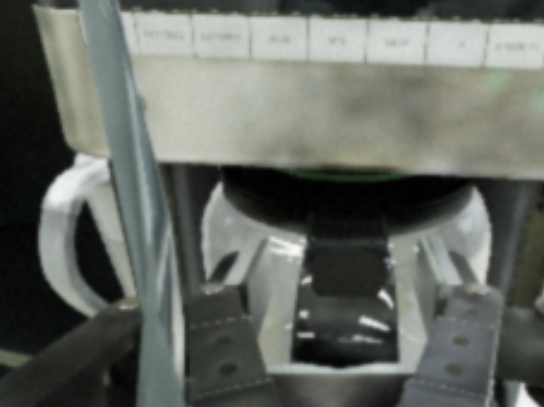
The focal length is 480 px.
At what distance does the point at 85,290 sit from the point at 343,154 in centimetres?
38.9

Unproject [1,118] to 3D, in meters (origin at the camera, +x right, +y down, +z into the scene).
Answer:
(-0.423, -0.138, 0.845)

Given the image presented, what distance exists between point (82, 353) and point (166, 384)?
80 mm

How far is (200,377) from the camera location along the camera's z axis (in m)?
0.08

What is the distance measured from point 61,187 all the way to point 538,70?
0.42 meters

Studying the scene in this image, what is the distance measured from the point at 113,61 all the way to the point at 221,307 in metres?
0.08

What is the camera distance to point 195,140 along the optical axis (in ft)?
0.50

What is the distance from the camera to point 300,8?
0.13 metres

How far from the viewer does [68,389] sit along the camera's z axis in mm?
96

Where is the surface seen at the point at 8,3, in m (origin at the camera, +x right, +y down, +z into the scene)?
(-0.362, -0.284, 0.740)

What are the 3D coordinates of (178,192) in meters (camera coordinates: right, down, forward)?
(-0.043, -0.005, 0.243)

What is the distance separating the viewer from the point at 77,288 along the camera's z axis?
18.28 inches

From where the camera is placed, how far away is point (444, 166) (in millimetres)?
139

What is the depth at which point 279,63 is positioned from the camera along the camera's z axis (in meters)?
0.14

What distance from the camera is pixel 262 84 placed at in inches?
5.55

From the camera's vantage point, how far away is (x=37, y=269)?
784 mm

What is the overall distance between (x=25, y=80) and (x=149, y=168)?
84.8cm
